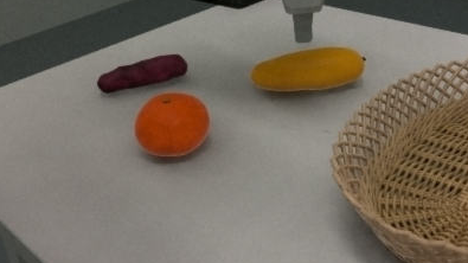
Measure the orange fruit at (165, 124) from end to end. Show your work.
True span ≈ 7.2 cm
Opposite edges: (135, 124), (209, 124)
Span in the image = 209 − 135 = 74 px
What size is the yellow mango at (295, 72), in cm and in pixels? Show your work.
True span ≈ 12.8 cm
Opposite edges: (251, 79), (363, 62)
Span in the image = √((363 − 251)² + (79 − 62)²) = 113 px
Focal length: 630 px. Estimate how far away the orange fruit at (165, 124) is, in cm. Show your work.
Distance = focal length × true span / span in the image = 630 × 7.2 / 74 = 61.3 cm
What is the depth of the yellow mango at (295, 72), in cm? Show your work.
Distance = focal length × true span / span in the image = 630 × 12.8 / 113 = 71.4 cm
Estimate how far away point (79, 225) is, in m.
0.544
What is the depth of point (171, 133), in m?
0.598
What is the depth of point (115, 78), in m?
0.766
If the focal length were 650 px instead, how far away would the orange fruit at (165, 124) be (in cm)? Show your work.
Distance = focal length × true span / span in the image = 650 × 7.2 / 74 = 63.2 cm
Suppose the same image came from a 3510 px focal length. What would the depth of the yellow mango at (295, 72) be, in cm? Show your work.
Distance = focal length × true span / span in the image = 3510 × 12.8 / 113 = 397.6 cm
